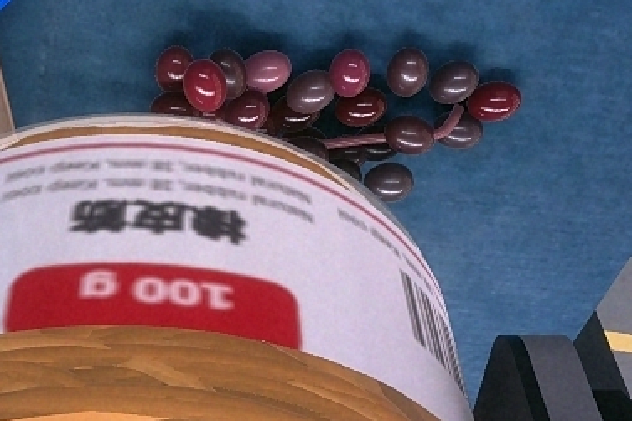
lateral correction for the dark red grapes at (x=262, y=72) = Right
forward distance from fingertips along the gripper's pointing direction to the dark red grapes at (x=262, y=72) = 246 mm
